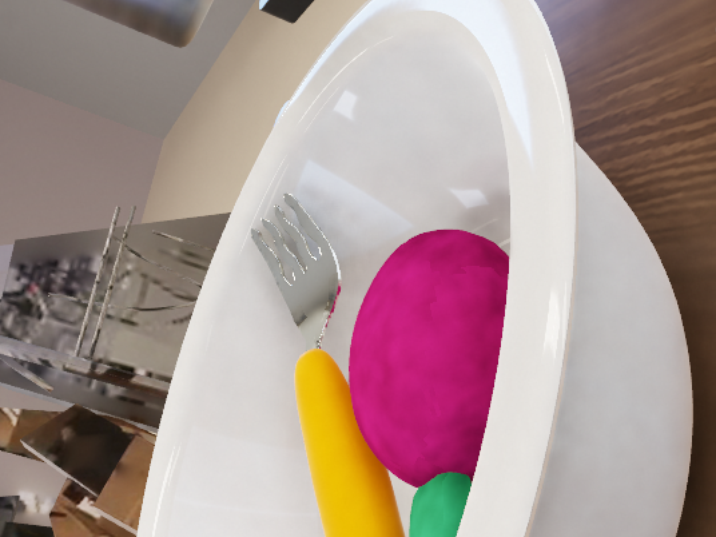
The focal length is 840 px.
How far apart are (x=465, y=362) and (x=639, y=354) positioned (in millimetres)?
50

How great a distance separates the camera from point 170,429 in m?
0.271

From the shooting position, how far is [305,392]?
0.227 m

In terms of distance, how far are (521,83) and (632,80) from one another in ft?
0.348

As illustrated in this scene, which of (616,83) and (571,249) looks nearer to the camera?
(571,249)

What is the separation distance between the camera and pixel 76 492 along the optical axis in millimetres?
1936

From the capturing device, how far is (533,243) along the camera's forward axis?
11.4 centimetres

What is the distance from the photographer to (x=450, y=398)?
0.601 feet

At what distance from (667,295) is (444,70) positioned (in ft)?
0.238

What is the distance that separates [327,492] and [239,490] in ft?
0.203

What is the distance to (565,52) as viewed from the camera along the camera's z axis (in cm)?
25.9

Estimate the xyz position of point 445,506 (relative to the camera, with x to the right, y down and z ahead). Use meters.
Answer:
(0.019, 0.052, 0.184)

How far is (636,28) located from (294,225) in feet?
0.365

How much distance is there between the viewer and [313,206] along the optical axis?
0.860 ft

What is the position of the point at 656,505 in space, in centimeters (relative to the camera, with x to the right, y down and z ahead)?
(4.9, 3.9, 14.1)

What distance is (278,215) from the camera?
0.260 m

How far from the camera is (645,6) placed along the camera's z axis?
231 mm

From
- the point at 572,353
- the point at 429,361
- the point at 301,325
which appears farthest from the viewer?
the point at 301,325

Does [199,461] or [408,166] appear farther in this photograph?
[199,461]

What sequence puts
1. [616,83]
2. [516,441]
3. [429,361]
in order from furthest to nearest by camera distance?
1. [616,83]
2. [429,361]
3. [516,441]

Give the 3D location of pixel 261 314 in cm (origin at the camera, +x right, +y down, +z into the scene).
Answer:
(-3.2, 1.5, 27.6)

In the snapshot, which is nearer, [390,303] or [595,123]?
[390,303]

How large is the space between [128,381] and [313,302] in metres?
1.584
